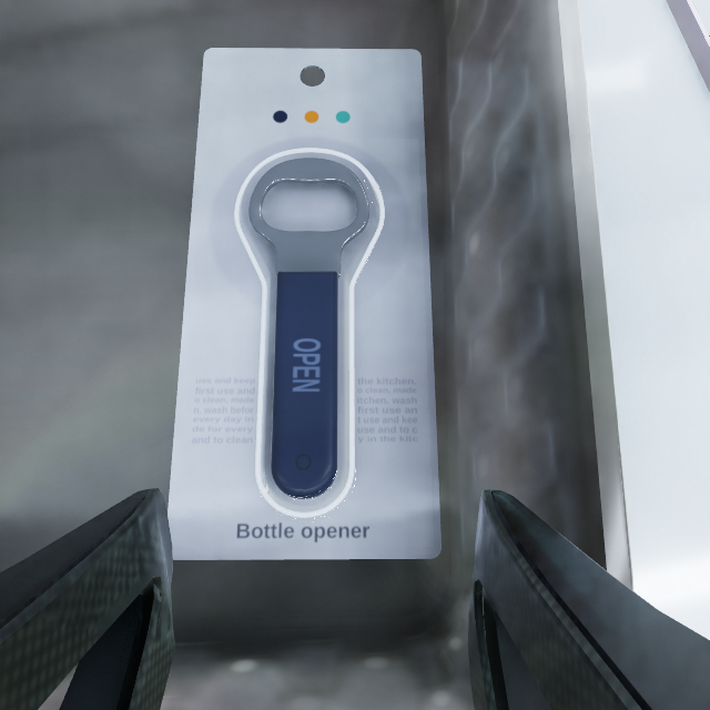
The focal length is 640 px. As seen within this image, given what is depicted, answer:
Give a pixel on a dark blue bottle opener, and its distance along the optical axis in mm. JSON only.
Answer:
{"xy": [320, 422], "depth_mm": 168}

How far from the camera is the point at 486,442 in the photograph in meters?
0.155

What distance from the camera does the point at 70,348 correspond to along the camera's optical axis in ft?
0.600

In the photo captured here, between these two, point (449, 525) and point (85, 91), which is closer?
point (449, 525)

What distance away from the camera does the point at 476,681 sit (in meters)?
0.080

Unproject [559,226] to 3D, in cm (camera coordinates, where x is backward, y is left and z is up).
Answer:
(-13.5, -4.3, 2.7)

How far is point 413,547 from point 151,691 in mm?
97

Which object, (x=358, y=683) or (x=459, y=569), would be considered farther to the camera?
(x=459, y=569)

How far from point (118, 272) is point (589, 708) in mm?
175

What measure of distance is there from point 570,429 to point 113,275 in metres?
0.136

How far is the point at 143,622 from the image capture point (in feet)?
0.275

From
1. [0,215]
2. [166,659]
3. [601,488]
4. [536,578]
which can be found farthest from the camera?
[0,215]

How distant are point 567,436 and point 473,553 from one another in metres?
0.048

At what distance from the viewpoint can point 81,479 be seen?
0.172 metres

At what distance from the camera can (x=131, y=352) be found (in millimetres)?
183

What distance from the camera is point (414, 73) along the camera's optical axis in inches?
8.31

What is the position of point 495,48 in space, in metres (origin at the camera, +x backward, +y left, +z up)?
(-0.173, -0.038, 0.083)

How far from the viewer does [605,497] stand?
11.5cm
